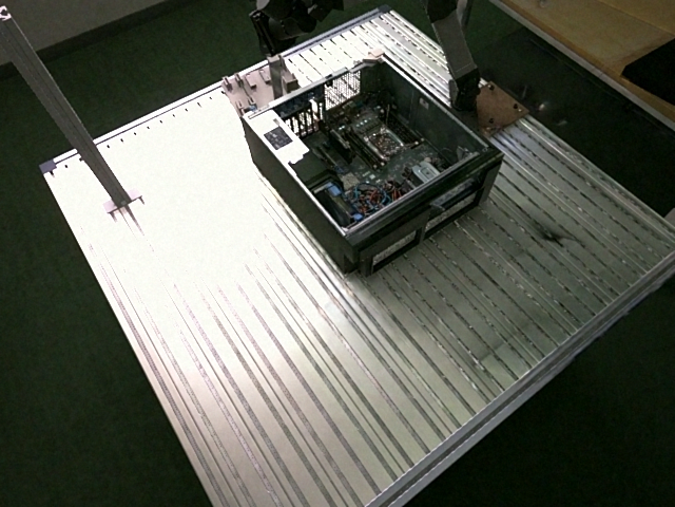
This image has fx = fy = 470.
deeper of the point at x=90, y=431 and the open computer case seen at x=430, y=145: The point at x=90, y=431.
deeper of the point at x=538, y=396 and the point at x=208, y=432: The point at x=538, y=396.
deeper of the point at x=590, y=439 and the point at x=319, y=187: The point at x=590, y=439.
